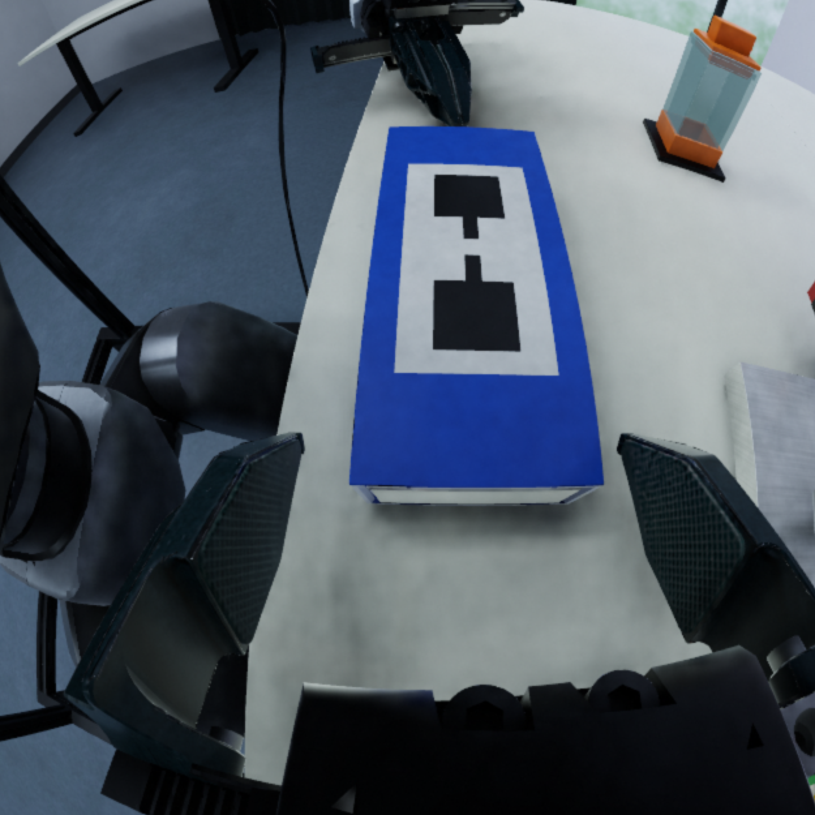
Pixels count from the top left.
From the current fingertip position, the clear container is reached by moving 146 mm right, 135 mm up and 123 mm forward.
If you compare the sleeve and the orange stopper, the one nearest the gripper jaws is the sleeve.
From the wrist cam's viewpoint, getting the tool on pixel (681, 197) means going up.
Along its own axes, the gripper should go toward pixel (596, 112) by 99 mm right and 121 mm up.
Along where the gripper points, the separation between its tips and pixel (596, 112) is 194 mm.
The approach-axis offset between the TCP and pixel (337, 324) is 62 mm.
For the jaws to point directly at pixel (337, 324), the camera frame direction is up.
